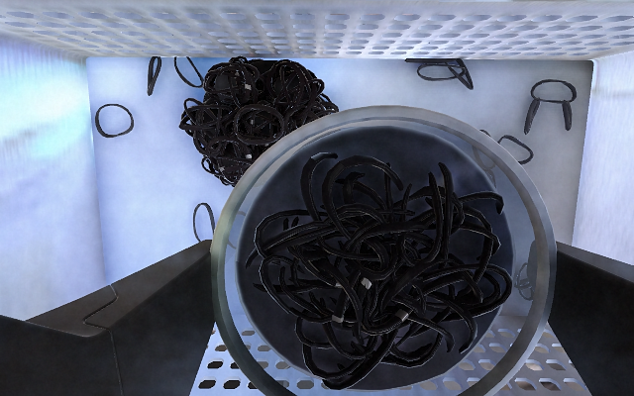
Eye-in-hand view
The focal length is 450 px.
- How far does the rubber bands seen at column 332, row 231 lie from the point of view of this shot?
1) 0.20 meters 2) 0.11 meters 3) 0.06 meters 4) 0.38 meters
- 2
- Estimate the rubber bands seen at column 332, row 231's real width, not how big it looks in the image.
1) 0.02 meters 2) 0.01 meters 3) 0.03 meters 4) 0.07 meters
- 4
